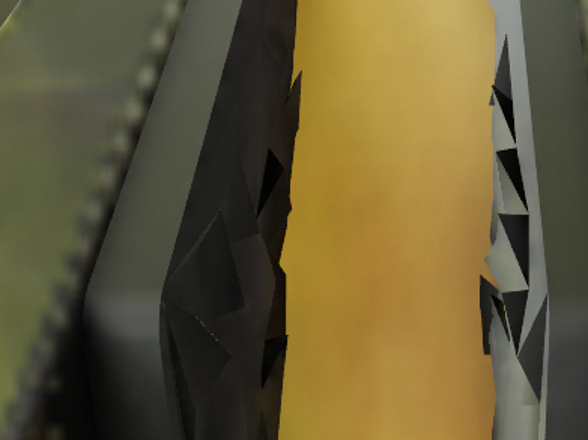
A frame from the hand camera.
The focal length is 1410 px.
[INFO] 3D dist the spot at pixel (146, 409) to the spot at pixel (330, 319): 0.024 metres
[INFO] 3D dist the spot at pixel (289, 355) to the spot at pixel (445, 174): 0.010 metres
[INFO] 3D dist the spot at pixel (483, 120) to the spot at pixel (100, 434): 0.030 metres
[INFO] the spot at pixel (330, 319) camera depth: 0.062 metres
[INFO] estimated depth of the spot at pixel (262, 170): 0.056 metres
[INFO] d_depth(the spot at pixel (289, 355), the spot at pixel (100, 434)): 0.023 metres
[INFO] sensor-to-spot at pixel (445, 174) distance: 0.062 metres
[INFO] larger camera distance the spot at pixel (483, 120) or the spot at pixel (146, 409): the spot at pixel (483, 120)
